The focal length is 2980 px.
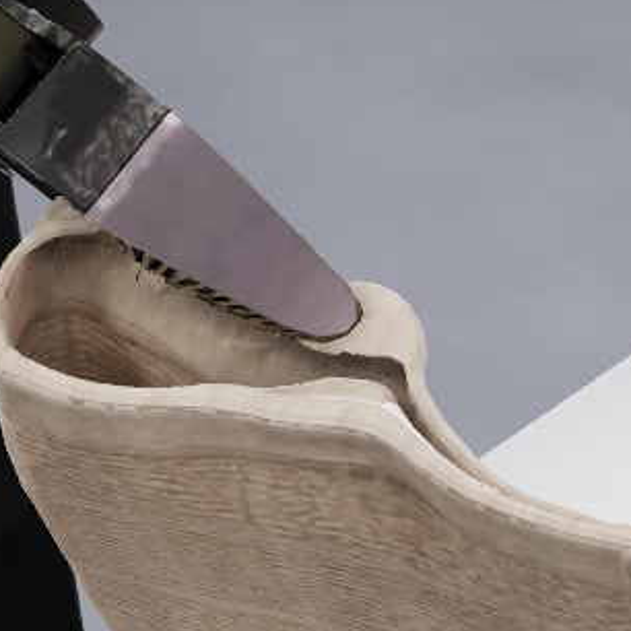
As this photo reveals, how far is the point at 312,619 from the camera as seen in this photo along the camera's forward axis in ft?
2.048

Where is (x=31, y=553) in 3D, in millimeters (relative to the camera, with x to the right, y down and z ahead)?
(-162, 136, 1705)

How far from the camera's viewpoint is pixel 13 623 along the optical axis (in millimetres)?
1707

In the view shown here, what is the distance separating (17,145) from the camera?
59.1 centimetres

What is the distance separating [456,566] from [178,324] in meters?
0.079

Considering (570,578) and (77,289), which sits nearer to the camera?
(570,578)

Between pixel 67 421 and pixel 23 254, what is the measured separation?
3.9cm

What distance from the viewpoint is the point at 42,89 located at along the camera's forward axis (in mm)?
594

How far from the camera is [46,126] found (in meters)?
0.590

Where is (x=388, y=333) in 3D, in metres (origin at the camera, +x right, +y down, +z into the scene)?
(0.014, 0.003, 0.576)

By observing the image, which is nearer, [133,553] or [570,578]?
[570,578]

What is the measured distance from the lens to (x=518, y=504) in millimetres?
546

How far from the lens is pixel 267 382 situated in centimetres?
59.6

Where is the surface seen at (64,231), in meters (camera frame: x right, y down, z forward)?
(-0.052, -0.017, 0.614)

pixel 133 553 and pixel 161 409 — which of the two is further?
pixel 133 553

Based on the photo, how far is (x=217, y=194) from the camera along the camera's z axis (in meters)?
0.575

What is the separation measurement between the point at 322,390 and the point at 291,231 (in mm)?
31

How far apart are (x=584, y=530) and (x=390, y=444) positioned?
0.042 m

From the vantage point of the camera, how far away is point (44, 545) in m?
1.711

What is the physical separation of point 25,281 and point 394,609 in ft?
0.336

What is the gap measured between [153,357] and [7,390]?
1.30 inches
